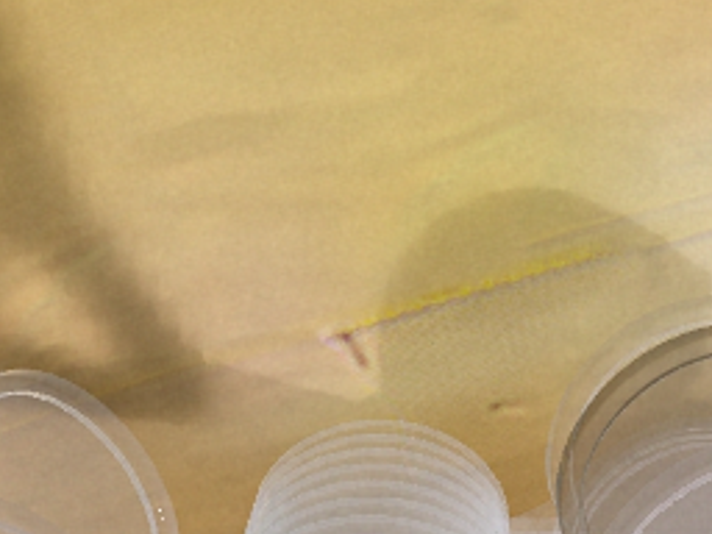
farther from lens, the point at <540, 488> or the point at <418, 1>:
The point at <540, 488>.
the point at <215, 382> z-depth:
14.6 centimeters.
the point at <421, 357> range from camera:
14.6 centimeters.
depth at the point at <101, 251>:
13.7 centimeters.
